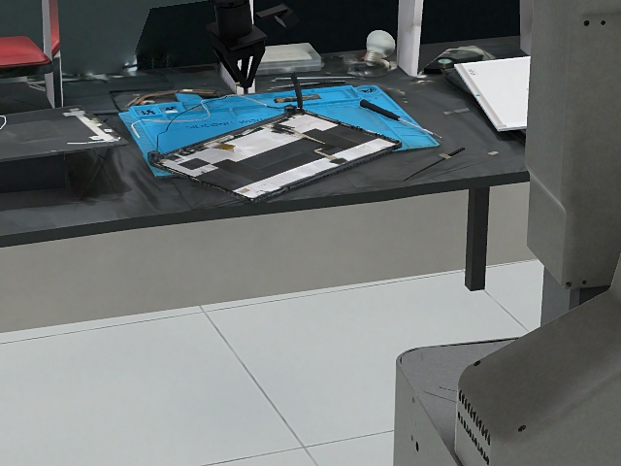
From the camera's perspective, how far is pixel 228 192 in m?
2.677

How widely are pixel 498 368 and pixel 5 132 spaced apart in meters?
0.856

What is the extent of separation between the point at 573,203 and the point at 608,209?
5.2cm

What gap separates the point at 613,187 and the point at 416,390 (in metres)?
0.433

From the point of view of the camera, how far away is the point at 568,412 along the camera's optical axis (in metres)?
2.300

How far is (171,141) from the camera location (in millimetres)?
2882

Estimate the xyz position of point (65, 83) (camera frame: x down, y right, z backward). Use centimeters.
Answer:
(-25.5, -41.7, -313.7)

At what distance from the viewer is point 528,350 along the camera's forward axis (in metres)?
2.433

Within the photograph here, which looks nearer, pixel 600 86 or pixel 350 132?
pixel 600 86

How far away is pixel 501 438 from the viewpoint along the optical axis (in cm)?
232.4

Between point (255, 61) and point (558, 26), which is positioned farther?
point (255, 61)

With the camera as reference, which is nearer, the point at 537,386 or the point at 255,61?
the point at 537,386

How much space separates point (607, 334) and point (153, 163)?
77.9 centimetres

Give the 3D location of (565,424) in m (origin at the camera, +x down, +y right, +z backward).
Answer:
(0.240, 0.319, -2.306)

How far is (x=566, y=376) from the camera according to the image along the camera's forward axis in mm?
2347

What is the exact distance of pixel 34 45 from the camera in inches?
119.62

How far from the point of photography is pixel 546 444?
90.97 inches
